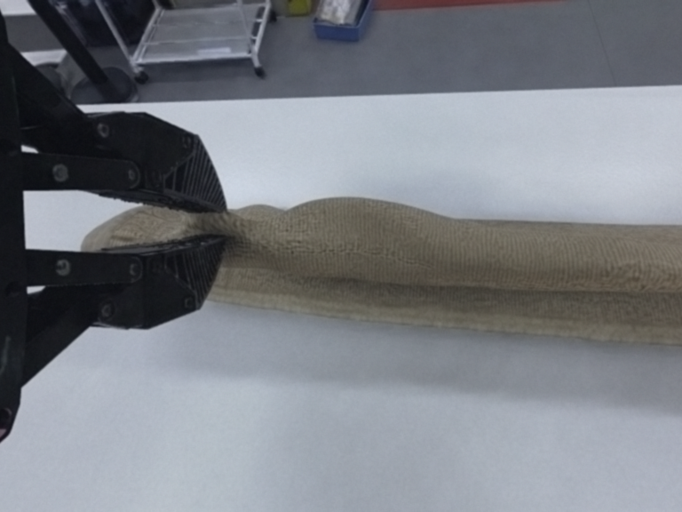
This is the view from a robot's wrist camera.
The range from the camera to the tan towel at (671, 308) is 0.22 metres.
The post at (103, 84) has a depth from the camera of 1.67 metres.
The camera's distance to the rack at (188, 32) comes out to 1.72 metres.
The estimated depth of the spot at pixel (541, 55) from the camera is 1.51 metres.
